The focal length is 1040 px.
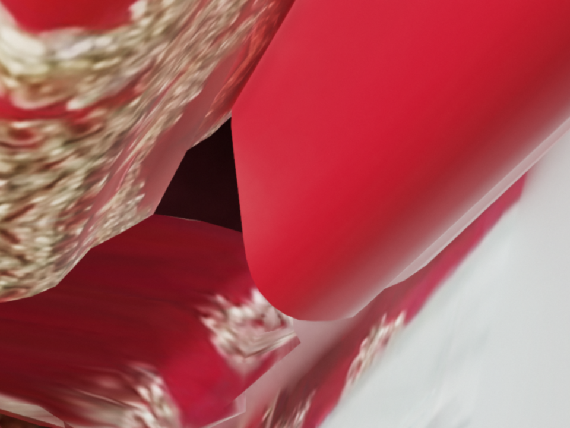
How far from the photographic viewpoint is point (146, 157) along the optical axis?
0.327 m

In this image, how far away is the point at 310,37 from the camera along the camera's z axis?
13.56 inches

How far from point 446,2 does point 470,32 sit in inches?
0.49

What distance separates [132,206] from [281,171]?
54 mm

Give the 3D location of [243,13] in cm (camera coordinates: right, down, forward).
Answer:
(-1.1, -5.4, 28.1)

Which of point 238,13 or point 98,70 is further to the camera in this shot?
point 238,13

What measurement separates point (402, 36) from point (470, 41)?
0.099 feet

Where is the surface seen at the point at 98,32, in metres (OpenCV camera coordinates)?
(-0.041, -0.040, 0.228)

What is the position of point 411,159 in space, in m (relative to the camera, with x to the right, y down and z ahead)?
(0.036, -0.015, 0.291)

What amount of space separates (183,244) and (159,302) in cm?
4.9

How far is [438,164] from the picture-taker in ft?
0.944

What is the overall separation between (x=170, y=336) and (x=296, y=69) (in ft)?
0.783

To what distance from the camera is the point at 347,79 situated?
31.4 cm

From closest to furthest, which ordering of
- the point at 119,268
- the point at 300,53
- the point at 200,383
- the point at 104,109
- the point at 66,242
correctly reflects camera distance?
the point at 104,109, the point at 66,242, the point at 300,53, the point at 119,268, the point at 200,383

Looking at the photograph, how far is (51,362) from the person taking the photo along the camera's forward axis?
561mm

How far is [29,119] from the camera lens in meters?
0.253

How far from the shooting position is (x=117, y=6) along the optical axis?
0.727 ft

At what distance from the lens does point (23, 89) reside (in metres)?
0.243

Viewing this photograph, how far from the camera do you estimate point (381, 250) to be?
332 mm

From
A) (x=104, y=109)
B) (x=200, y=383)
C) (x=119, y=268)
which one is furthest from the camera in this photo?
(x=200, y=383)

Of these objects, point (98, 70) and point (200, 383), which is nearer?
point (98, 70)
